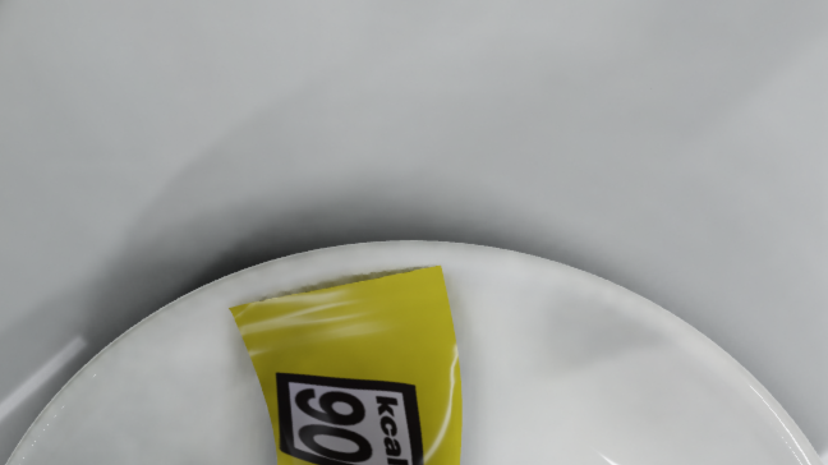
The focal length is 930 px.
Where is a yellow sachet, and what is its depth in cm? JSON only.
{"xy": [317, 358], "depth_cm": 11.7}
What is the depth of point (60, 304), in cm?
13.6
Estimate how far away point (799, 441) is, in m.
0.114
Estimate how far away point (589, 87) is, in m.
0.128
